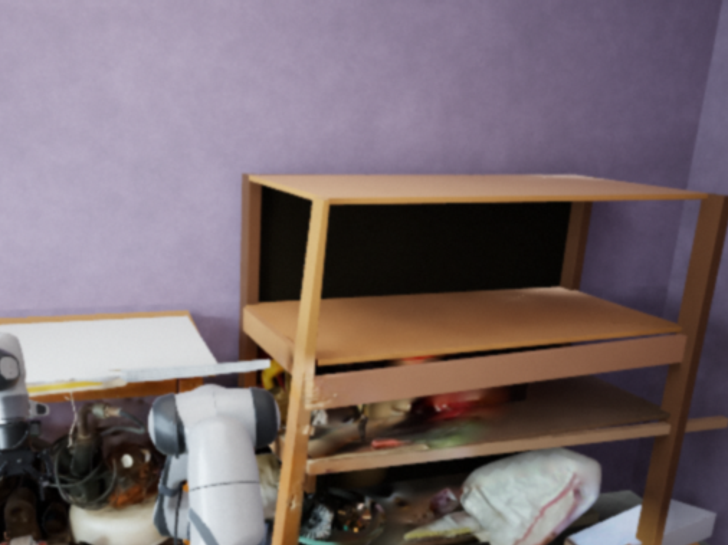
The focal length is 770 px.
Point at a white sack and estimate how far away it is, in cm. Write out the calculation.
Position in the image: (528, 504)
Edges: (483, 526), (586, 456)
Span in pixels = sqrt((586 - 483)^2 + (526 - 456)^2) = 125 px
Actual span: about 40.7 cm
Distance from the camera = focal length * actual span / span in pixels = 770 * 40.7 / 125 = 250.7 cm
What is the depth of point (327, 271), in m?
2.40
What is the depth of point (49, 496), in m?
2.26
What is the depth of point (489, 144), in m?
2.50
